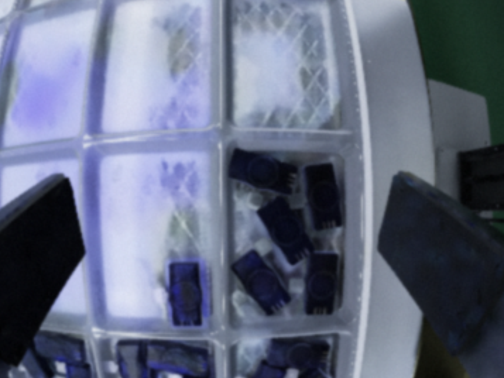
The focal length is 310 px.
Prompt: Sideways adjustment for point x=41, y=363? I need it in millimetres.
Response: About 118 mm left.

Prompt: Sideways adjustment for point x=391, y=74? I need it in millimetres.
Response: About 109 mm right.

Prompt: To get point x=41, y=363 straight ahead of the gripper, up or down in its camera view?
Response: The gripper should go down.

Prompt: What is the vertical displacement of point x=391, y=74 from the gripper axis in the gripper frame? I need it in millimetres.
Response: Looks like 46 mm up.

